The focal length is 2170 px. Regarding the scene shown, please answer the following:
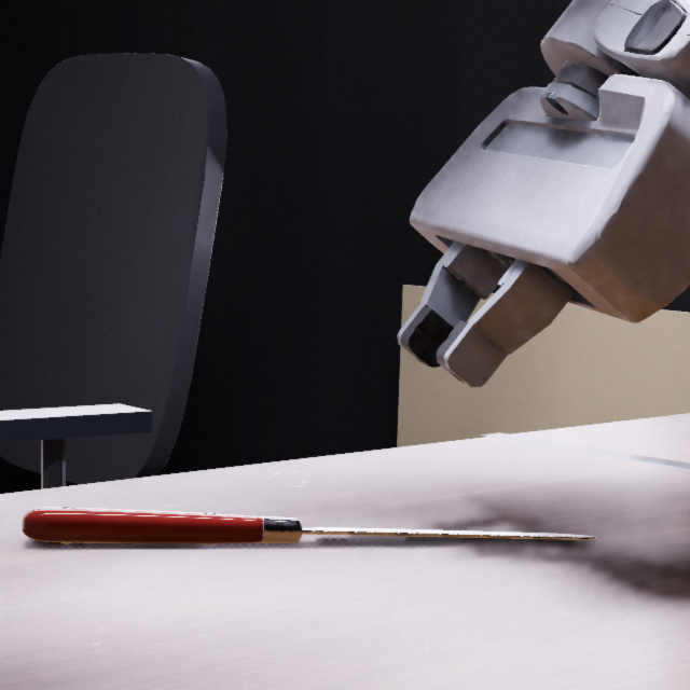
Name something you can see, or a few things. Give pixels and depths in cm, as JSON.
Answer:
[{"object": "knife", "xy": [67, 520], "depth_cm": 77.3}]

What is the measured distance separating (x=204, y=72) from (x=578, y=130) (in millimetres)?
1918

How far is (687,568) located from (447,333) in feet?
0.43

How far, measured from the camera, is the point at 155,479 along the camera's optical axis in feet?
3.06

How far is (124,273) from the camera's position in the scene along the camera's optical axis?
108.37 inches

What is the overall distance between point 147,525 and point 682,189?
8.83 inches

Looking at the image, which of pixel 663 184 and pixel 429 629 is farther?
pixel 663 184

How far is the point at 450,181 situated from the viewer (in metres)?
0.88

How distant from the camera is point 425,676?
1.996 feet

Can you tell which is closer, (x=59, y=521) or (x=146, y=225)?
(x=59, y=521)

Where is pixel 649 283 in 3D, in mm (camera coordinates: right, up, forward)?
(102, 21, 725)

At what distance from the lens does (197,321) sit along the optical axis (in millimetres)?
2658

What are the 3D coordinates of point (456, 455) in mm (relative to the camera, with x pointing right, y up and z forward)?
(53, -53, 1033)

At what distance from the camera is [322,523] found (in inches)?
33.12

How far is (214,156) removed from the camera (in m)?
2.65

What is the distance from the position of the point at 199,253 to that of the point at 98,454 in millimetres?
300

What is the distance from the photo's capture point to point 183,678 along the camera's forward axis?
1.958 feet

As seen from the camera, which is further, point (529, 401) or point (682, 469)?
point (529, 401)
